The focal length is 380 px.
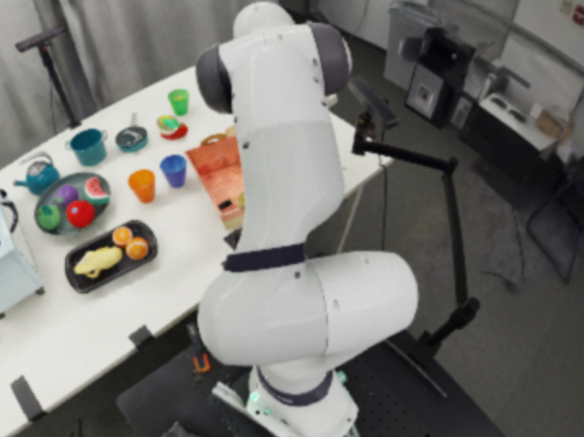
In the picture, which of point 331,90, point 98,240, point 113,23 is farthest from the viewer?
point 113,23

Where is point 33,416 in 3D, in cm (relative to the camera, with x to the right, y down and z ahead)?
(-56.8, 44.6, 62.1)

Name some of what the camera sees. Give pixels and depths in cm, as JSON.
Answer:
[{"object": "teal kettle", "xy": [33, 186], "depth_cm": 98.7}, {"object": "plush banana", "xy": [88, 263], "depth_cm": 82.7}, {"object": "teal pot", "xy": [85, 145], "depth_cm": 114.8}]

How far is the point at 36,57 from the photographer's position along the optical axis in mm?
1327

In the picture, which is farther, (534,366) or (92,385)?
(534,366)

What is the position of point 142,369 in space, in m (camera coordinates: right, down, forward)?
(-0.632, 0.654, 1.449)

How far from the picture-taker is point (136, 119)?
127.7 centimetres

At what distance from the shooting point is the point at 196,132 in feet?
4.076

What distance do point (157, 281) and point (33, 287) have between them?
32.9 cm

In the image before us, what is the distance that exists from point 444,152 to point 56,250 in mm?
2481

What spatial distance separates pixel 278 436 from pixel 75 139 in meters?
1.086

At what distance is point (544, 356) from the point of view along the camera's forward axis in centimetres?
168.6

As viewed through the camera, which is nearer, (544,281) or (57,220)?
(57,220)

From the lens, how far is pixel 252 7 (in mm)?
519

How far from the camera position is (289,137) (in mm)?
368

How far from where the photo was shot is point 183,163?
106.7 centimetres

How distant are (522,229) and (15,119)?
2982 millimetres

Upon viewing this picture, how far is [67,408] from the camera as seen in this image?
1.276 metres
